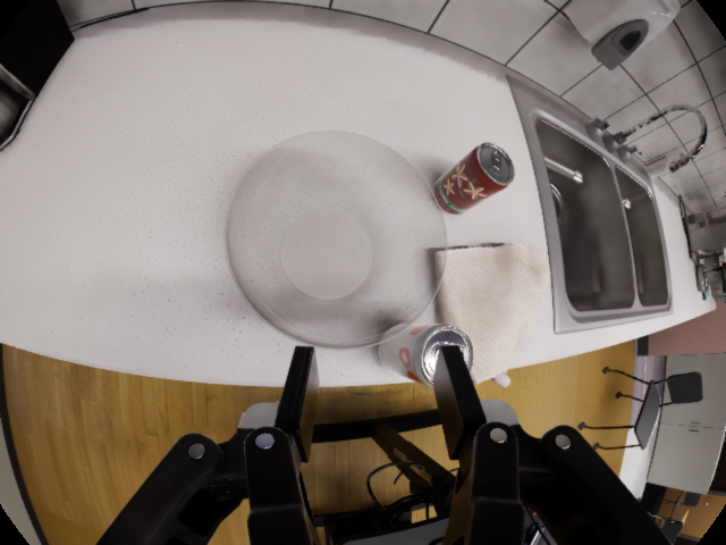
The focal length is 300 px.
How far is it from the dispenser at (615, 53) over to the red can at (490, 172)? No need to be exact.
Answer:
Looks like 0.43 meters.
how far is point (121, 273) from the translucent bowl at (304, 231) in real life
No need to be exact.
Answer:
Around 0.22 meters.
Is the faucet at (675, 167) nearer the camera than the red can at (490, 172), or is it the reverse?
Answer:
The nearer one is the red can.
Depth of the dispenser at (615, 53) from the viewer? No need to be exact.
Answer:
It's 0.29 meters away.
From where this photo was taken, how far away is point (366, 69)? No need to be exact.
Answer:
I'd estimate 0.39 meters.
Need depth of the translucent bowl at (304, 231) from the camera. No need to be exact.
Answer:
The translucent bowl at (304, 231) sits about 0.32 meters away.
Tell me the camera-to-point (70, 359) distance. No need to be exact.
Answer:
0.22 meters, roughly.
